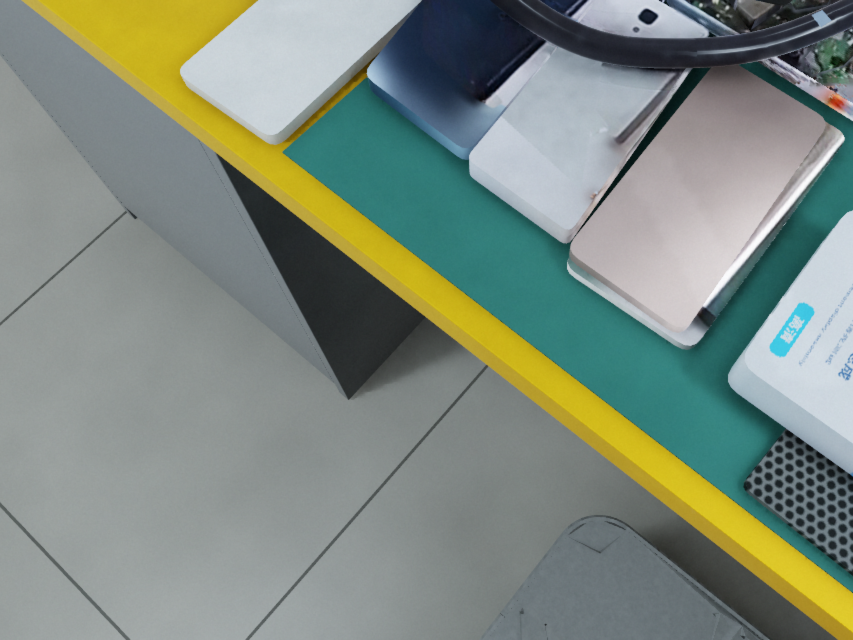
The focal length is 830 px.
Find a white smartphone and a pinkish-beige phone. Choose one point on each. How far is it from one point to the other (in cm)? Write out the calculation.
White smartphone: pixel (562, 127), depth ≈ 43.3 cm
Pinkish-beige phone: pixel (699, 201), depth ≈ 41.6 cm
Offset in the image plane ≈ 7.9 cm
Depth offset = 43.3 - 41.6 = 1.7 cm
Distance = sqrt(offset in the image plane^2 + depth offset^2) = sqrt(7.9^2 + 1.7^2) = 8.1 cm
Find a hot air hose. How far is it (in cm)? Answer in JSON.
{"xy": [789, 37], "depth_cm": 43.0}
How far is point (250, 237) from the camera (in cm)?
75.2
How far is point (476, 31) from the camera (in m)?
0.464
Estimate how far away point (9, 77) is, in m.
1.404
